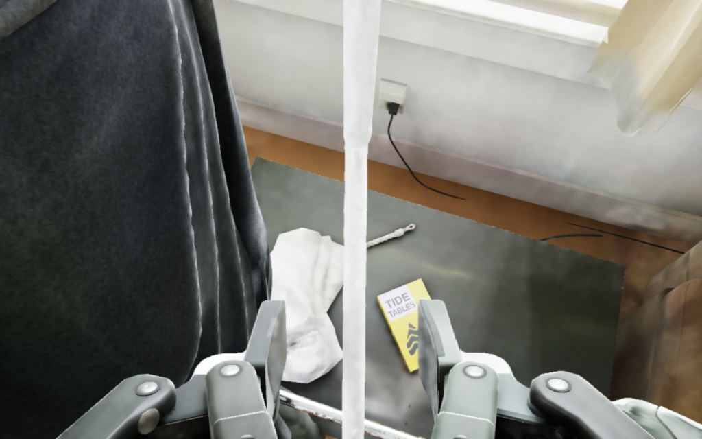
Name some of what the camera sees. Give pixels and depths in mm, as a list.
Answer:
- white plastic hanger (361,114): 133 mm
- metal clothes stand (334,415): 787 mm

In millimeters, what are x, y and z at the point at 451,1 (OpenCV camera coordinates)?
(210, -455, 1234)

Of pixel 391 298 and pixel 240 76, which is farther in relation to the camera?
pixel 240 76

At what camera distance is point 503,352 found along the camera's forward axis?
49.08 inches

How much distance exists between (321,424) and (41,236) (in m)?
0.968

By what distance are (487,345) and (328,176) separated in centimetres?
88.8

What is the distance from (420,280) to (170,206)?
0.952 metres

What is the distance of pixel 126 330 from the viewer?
375 mm

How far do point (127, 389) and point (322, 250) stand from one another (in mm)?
1173

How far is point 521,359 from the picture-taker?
124.1cm

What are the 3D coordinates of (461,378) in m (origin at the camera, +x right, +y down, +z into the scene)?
(0.026, 0.037, 0.137)

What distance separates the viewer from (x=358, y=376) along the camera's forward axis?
17.8 cm

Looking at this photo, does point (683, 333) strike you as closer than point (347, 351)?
No

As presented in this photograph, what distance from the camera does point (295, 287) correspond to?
1.260m

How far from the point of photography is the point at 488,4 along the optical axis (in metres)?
1.230

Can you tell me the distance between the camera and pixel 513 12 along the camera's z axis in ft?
4.003

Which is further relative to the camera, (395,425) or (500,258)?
(500,258)

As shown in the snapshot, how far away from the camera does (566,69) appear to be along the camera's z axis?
4.366 feet
